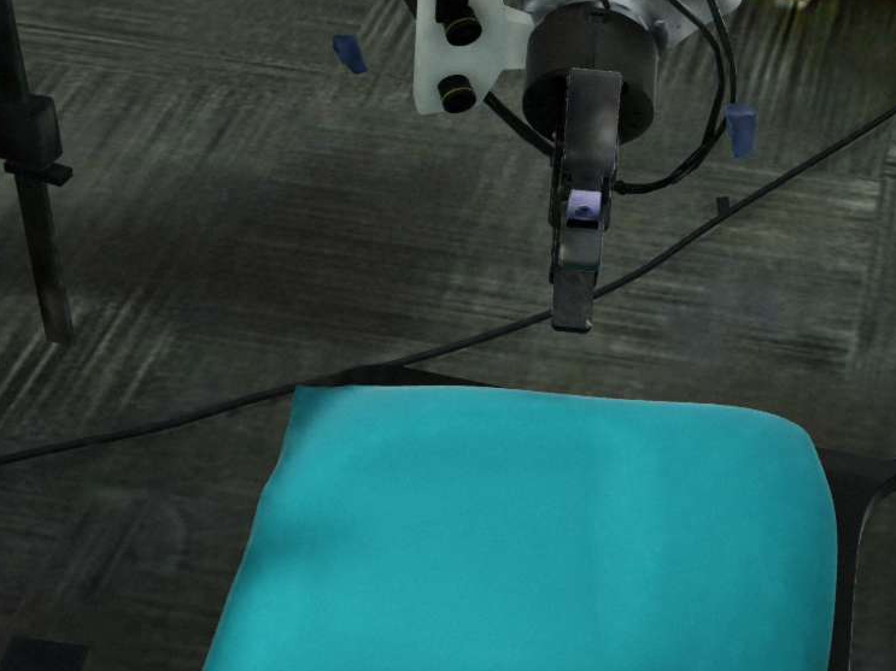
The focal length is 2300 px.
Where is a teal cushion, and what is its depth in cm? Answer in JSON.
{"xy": [523, 578], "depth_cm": 111.0}
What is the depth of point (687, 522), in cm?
112.1
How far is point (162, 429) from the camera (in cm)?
201.0
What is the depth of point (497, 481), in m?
1.165
